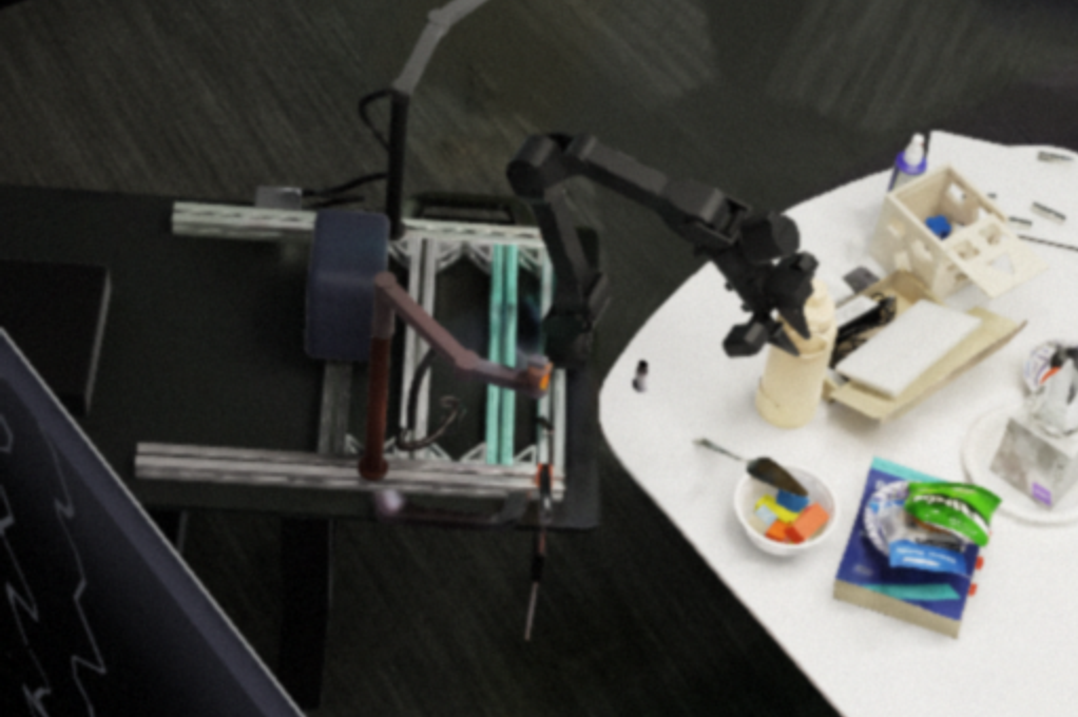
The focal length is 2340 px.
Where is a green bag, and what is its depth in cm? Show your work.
Position in the image: (979, 505)
Edges: (909, 487), (991, 520)
Size in pixels = sqrt((991 - 909)^2 + (520 - 487)^2) = 88 px
Real size: about 13.0 cm
Distance = focal length * real size / size in pixels = 2340 * 13.0 / 88 = 345.7 cm
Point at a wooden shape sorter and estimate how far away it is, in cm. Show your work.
Position in the image: (948, 266)
Edges: (918, 280), (995, 203)
Size in pixels = sqrt((995 - 918)^2 + (280 - 203)^2) = 109 px
Real size: about 17.0 cm
Distance = focal length * real size / size in pixels = 2340 * 17.0 / 109 = 365.0 cm
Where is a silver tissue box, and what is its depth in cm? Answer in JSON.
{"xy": [1030, 460], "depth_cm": 344.6}
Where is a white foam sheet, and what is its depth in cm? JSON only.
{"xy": [914, 338], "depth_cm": 358.2}
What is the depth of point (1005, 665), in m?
3.301
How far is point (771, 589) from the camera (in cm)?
333.4
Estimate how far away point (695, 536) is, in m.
3.375
